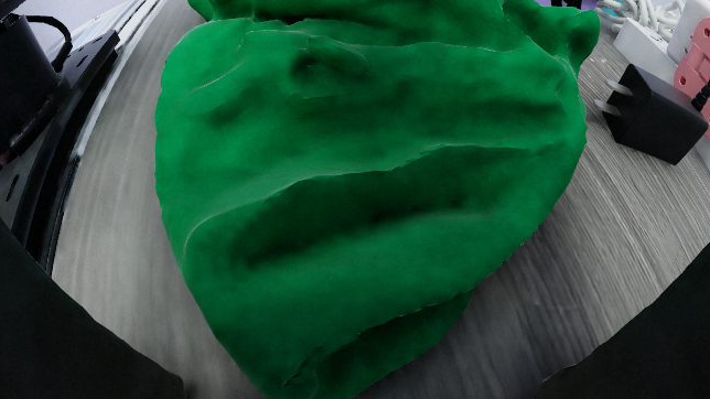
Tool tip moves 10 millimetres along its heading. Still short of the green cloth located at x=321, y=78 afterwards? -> yes
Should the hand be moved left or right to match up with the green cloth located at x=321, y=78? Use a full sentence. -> For alignment with the green cloth located at x=321, y=78, the direction of travel is left.
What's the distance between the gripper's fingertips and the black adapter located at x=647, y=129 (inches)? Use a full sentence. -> The black adapter located at x=647, y=129 lies roughly 6.3 inches from the fingertips.
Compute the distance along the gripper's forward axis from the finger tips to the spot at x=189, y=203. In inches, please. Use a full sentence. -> The gripper's remaining advance to be level with the spot at x=189, y=203 is 0.2 inches.
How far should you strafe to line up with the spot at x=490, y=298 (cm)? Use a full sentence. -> Compared with the fingertips, the spot at x=490, y=298 sits off to the side by 3.7 centimetres right.
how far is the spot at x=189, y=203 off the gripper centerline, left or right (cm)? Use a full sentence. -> The lateral move that lines the hand up with the spot at x=189, y=203 is 4.1 centimetres left.
